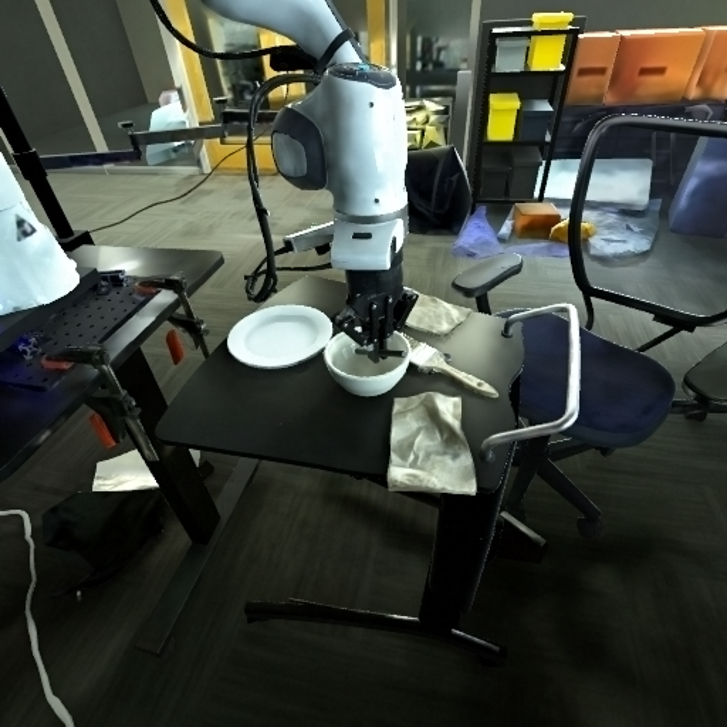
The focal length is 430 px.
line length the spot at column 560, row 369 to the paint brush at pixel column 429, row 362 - 462 millimetres.
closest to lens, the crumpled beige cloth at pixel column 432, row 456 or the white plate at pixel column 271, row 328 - The crumpled beige cloth.
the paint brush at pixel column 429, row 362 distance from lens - 708 millimetres.
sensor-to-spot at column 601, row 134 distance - 1087 millimetres.
